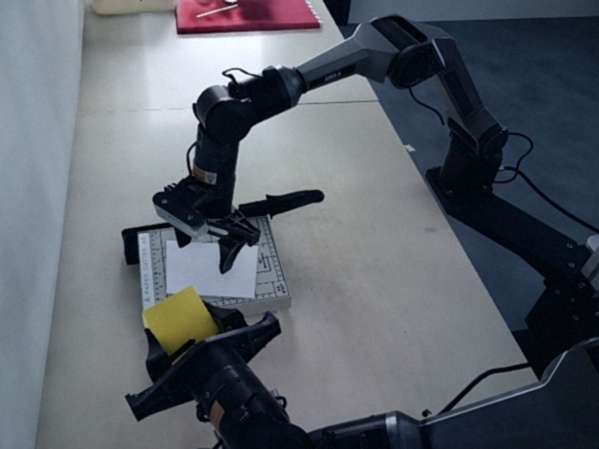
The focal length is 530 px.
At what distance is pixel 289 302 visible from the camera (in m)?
0.809

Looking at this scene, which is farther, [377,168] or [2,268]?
[377,168]

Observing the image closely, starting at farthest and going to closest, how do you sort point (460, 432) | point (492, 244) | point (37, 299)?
point (492, 244) > point (37, 299) > point (460, 432)

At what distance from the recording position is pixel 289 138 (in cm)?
113.0

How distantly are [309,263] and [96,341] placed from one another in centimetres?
35.4

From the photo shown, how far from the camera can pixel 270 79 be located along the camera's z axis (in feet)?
2.152

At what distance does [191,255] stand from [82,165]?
1.145 ft

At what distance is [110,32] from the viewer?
1.387 m

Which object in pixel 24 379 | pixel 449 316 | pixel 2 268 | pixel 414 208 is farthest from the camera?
pixel 414 208

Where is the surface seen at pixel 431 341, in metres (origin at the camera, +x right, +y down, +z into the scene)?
(0.200, 0.178, 0.810)

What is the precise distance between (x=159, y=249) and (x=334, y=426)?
0.513 metres

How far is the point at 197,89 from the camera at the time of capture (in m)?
1.234

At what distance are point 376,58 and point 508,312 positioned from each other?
137.1cm

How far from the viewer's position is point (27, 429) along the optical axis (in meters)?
0.629

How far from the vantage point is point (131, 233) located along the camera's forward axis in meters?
0.868

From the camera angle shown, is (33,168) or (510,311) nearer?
(33,168)

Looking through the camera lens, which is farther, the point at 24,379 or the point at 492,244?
the point at 492,244

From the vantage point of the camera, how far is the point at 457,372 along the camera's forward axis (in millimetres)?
777

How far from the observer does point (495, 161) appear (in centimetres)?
96.8

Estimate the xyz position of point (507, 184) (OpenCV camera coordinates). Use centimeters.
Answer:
(87.7, -16.8, 226.9)

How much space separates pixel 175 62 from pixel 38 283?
75.9 centimetres

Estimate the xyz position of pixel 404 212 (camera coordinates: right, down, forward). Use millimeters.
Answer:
(197, -22, 1002)

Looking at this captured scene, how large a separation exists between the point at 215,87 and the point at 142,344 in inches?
14.96
